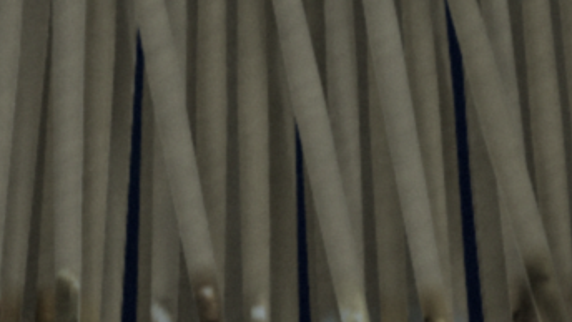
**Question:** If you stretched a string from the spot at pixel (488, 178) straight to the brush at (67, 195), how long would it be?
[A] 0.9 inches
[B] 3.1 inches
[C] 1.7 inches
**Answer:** [B]

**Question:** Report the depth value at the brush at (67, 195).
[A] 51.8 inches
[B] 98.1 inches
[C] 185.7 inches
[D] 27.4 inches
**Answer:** [D]

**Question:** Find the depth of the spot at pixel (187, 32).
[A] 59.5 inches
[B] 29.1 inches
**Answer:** [B]

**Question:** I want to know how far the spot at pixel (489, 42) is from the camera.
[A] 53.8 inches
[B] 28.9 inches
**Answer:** [B]

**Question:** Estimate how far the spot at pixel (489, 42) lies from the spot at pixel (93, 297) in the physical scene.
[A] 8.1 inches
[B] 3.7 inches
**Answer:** [B]

